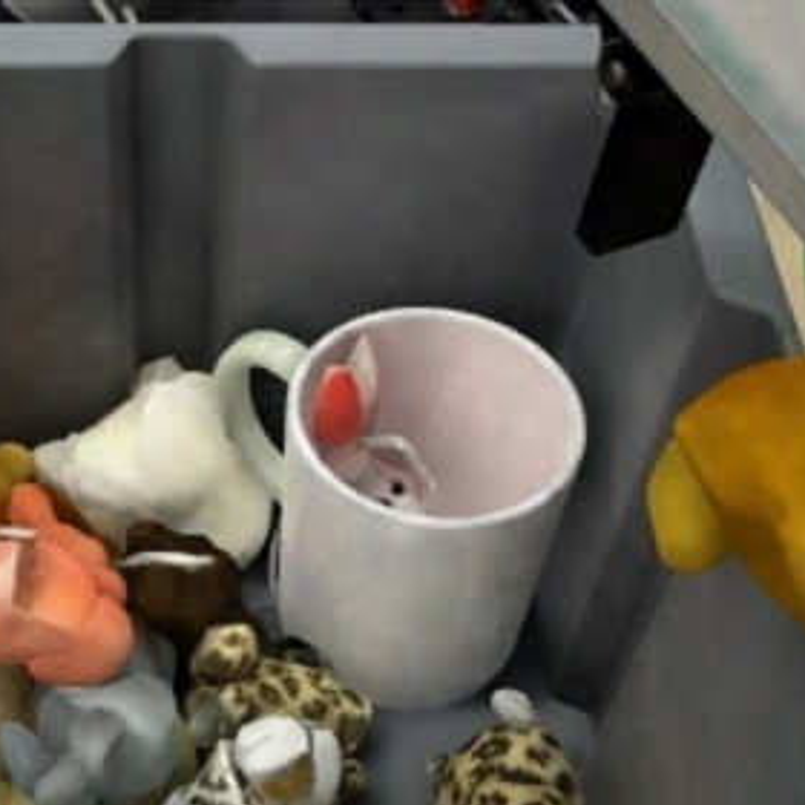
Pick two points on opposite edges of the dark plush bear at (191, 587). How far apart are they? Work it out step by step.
Physical size ~ 3.1 cm
Opposite edges: (135, 612), (238, 567)
Apparent size = sqrt((238 - 135)**2 + (612 - 567)**2) = 112 px
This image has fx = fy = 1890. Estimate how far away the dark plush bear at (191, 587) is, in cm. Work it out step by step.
Distance from the camera = focal length * physical size / apparent size = 1890 * 3.1 / 112 = 52.3 cm
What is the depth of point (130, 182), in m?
0.51
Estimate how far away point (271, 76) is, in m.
0.48
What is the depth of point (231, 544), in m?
0.55
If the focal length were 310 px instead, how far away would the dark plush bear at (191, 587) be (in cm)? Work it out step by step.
Distance from the camera = focal length * physical size / apparent size = 310 * 3.1 / 112 = 8.6 cm
